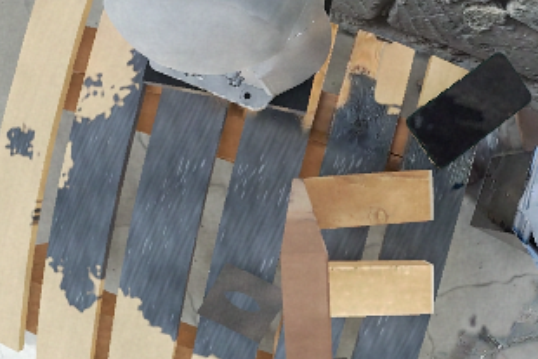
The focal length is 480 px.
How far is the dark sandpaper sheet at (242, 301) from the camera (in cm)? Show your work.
Real size ≈ 8.9 cm
Endpoints: (212, 287), (274, 317)
Size in pixels = sqrt((274 - 212)^2 + (317 - 287)^2) = 69 px
Distance = focal length * real size / size in pixels = 480 * 8.9 / 69 = 61.9 cm
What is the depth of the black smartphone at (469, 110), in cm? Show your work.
Real size ≈ 8.1 cm
Endpoints: (451, 84), (487, 135)
Size in pixels = sqrt((487 - 451)^2 + (135 - 84)^2) = 62 px
Distance = focal length * real size / size in pixels = 480 * 8.1 / 62 = 62.7 cm
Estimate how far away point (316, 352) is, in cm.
11.4
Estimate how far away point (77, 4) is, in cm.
55.6
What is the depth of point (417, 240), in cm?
61.2
